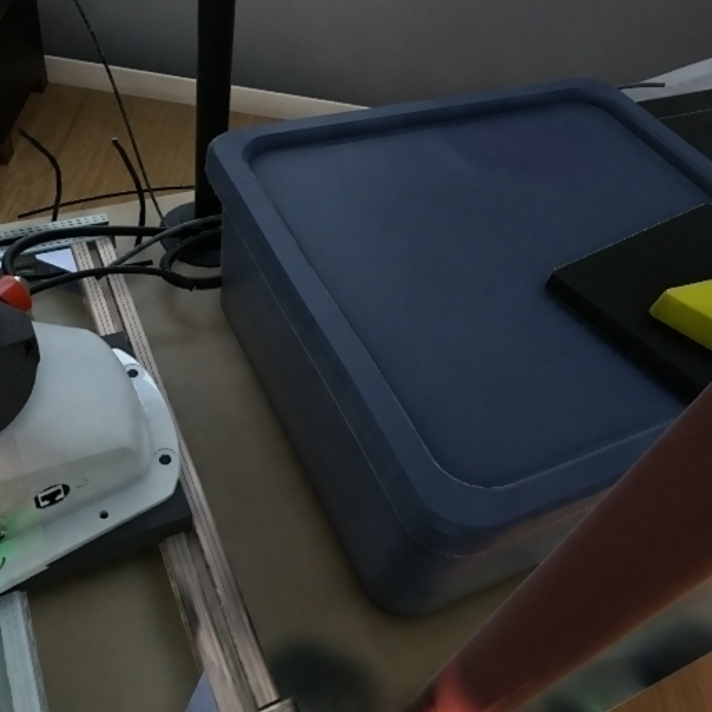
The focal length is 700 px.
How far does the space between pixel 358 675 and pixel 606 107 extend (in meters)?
0.56

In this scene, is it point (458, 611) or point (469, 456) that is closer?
point (469, 456)

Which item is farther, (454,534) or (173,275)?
(173,275)

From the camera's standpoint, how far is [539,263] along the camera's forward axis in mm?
534

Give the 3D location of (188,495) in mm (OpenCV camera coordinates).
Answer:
(-119, 99, 491)

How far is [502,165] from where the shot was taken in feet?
2.00

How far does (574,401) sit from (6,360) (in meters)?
0.34

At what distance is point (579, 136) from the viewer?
2.175ft

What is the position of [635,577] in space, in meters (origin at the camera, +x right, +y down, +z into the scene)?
(0.069, 0.055, 0.183)

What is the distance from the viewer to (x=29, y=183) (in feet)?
5.90

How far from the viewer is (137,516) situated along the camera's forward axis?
45.1 centimetres

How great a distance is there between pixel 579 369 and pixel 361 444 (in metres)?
0.16

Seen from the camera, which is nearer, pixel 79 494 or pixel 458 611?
pixel 79 494

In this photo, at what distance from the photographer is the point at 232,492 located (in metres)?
0.54

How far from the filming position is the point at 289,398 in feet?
1.79

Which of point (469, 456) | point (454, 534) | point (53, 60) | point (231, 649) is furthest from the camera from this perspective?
point (53, 60)

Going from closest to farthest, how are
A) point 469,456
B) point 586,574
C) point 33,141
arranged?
1. point 586,574
2. point 469,456
3. point 33,141

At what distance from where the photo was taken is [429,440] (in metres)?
0.41

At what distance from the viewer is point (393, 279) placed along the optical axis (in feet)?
1.62

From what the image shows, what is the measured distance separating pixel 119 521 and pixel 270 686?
13.7cm

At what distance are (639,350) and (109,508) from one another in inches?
14.26

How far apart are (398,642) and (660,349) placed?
263mm

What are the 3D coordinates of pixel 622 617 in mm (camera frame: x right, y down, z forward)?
(71, 70, 198)
